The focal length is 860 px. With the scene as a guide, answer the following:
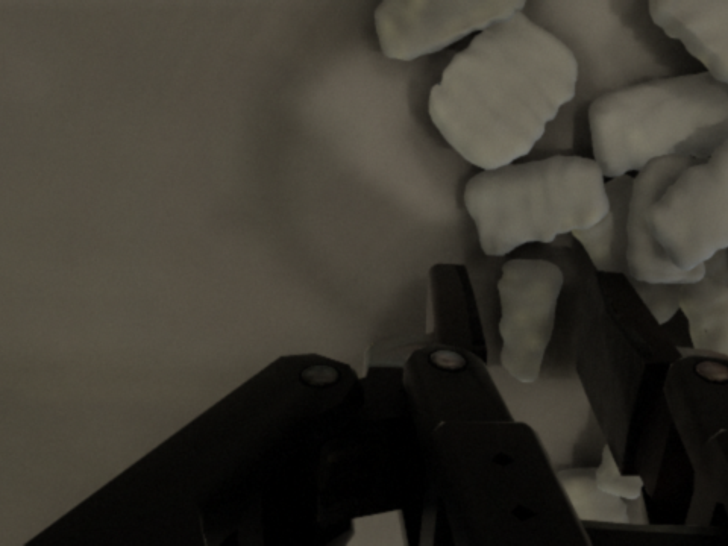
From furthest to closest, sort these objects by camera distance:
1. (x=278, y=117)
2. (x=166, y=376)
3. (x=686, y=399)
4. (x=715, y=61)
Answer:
(x=166, y=376) → (x=278, y=117) → (x=715, y=61) → (x=686, y=399)

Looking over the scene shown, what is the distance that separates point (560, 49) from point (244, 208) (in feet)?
0.222

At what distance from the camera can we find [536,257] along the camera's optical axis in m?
0.176

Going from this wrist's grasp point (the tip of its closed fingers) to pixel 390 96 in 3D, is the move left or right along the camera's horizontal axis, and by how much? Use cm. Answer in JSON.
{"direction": "left", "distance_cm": 2.5}

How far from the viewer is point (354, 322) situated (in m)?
0.182

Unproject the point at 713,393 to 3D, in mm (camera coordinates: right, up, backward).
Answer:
(47, -16, -117)

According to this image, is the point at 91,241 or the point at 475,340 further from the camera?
the point at 91,241

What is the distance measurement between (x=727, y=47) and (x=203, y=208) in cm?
10.0

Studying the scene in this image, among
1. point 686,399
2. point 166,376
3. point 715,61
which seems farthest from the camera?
point 166,376

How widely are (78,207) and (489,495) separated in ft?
0.385

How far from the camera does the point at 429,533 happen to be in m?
0.102

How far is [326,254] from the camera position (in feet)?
0.578

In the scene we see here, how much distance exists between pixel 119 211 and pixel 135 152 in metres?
0.013

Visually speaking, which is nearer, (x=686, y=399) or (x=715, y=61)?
(x=686, y=399)

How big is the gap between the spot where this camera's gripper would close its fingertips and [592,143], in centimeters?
3.5

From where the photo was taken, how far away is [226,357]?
186 mm

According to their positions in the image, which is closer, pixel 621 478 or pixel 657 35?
pixel 657 35

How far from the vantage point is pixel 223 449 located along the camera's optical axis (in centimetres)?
10.0

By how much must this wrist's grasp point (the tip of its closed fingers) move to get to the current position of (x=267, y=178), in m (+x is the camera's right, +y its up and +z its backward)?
(-0.049, 0.026, -0.002)

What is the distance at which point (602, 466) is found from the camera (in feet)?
0.599

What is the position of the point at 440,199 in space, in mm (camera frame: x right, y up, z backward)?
(15, 15, -171)

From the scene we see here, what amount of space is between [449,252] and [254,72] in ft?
0.174

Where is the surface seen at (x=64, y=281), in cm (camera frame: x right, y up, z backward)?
(-6.3, -0.2, -18.0)

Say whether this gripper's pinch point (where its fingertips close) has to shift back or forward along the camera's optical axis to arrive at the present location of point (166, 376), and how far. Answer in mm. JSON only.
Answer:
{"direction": "forward", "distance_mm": 19}

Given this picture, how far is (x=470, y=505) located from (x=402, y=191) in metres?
0.094

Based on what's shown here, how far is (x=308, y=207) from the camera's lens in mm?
173

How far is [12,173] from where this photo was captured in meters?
0.171
